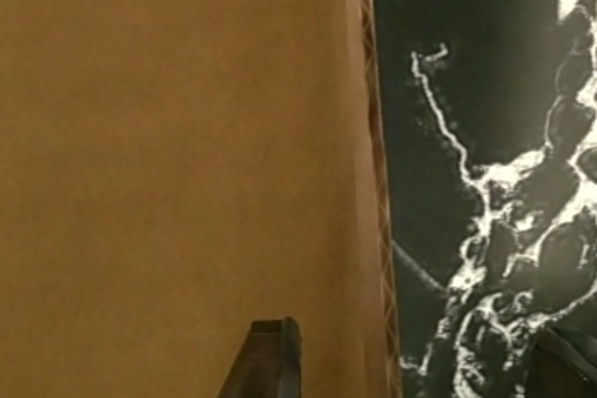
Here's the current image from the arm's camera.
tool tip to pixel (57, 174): 2.3 inches
